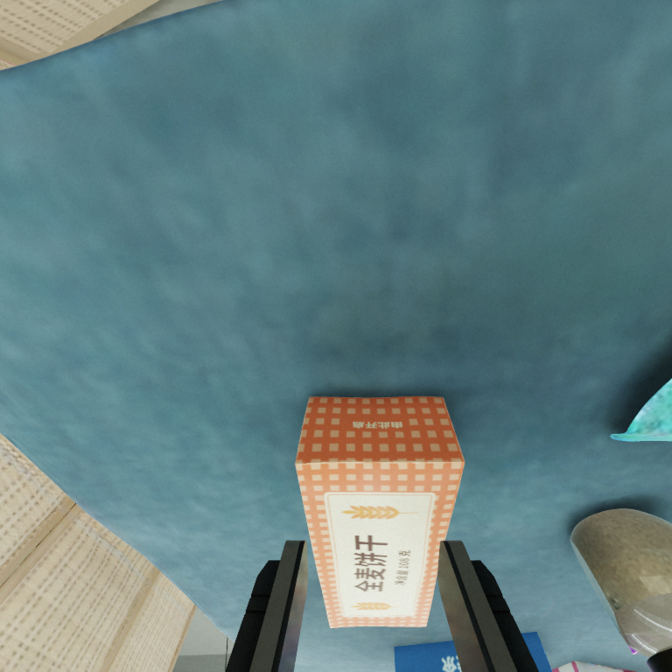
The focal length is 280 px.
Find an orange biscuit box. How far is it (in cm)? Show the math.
Location: (380, 533)
Endpoints: (305, 512), (452, 511)
Apparent size = sqrt((452 - 305)^2 + (512 - 511)^2) = 147 px
Real size ≈ 8.6 cm
Depth = focal length * real size / apparent size = 280 * 8.6 / 147 = 16.4 cm
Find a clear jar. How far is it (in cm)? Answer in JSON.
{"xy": [644, 591], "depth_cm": 19.4}
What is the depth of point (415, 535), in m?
0.174
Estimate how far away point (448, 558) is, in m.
0.091
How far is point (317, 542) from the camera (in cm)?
18.1
